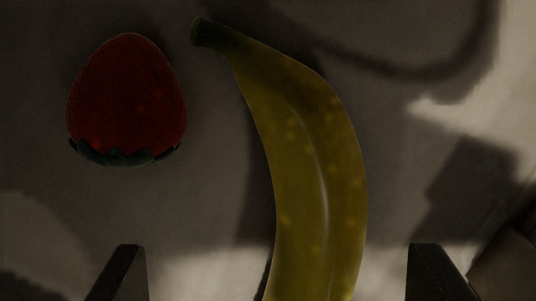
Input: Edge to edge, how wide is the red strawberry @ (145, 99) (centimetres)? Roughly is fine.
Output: 4
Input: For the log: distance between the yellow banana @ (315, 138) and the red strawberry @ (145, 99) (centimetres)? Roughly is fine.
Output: 6
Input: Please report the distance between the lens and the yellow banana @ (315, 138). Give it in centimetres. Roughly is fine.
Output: 19
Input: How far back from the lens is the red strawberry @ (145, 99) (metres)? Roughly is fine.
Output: 0.18
